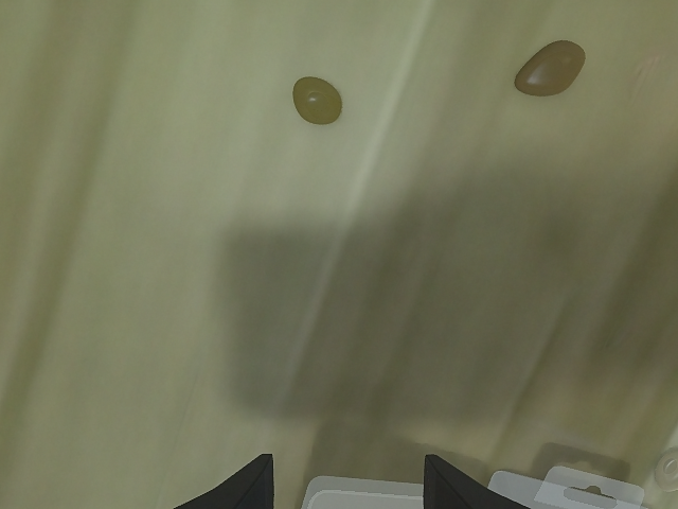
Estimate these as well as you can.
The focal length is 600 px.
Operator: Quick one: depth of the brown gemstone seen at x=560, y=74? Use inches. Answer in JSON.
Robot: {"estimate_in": 7.1}
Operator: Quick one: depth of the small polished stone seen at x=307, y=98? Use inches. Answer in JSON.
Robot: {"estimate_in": 7.2}
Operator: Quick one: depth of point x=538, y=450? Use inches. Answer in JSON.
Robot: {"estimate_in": 8.7}
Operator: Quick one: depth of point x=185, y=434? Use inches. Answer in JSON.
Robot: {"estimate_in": 8.8}
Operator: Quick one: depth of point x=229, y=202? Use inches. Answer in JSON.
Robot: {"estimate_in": 7.8}
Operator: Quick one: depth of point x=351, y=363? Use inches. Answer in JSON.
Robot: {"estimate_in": 8.4}
